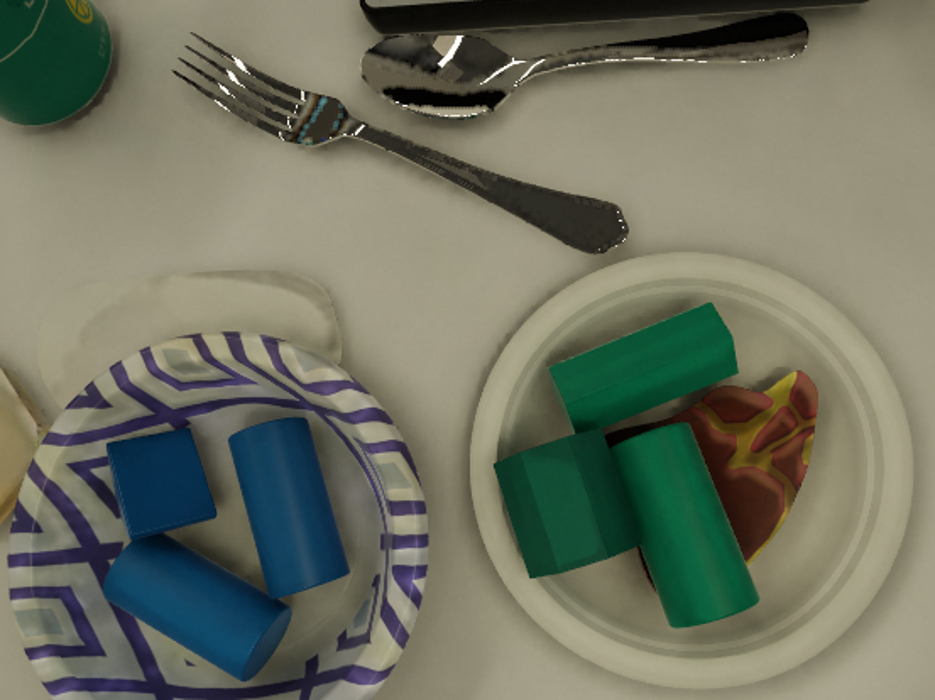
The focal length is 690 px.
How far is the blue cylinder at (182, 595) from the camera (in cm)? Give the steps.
Real size ≈ 6.4 cm
Edges: (117, 557), (275, 649)
Apparent size = √((275 - 117)² + (649 - 557)²) = 183 px
Depth = focal length × real size / apparent size = 690 × 6.4 / 183 = 24.1 cm
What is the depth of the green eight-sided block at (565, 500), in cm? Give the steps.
Real size ≈ 4.0 cm
Edges: (546, 443), (586, 564)
Apparent size = √((586 - 546)² + (564 - 443)²) = 127 px
Depth = focal length × real size / apparent size = 690 × 4.0 / 127 = 21.7 cm
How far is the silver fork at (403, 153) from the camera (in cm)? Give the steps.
Real size ≈ 19.1 cm
Edges: (186, 65), (621, 242)
Apparent size = √((621 - 186)² + (242 - 65)²) = 470 px
Depth = focal length × real size / apparent size = 690 × 19.1 / 470 = 28.0 cm
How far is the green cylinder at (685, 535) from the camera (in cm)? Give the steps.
Real size ≈ 6.0 cm
Edges: (646, 431), (717, 620)
Apparent size = √((717 - 646)² + (620 - 431)²) = 202 px
Depth = focal length × real size / apparent size = 690 × 6.0 / 202 = 20.5 cm
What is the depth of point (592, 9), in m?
0.271
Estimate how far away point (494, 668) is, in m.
0.257
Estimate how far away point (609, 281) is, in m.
0.254
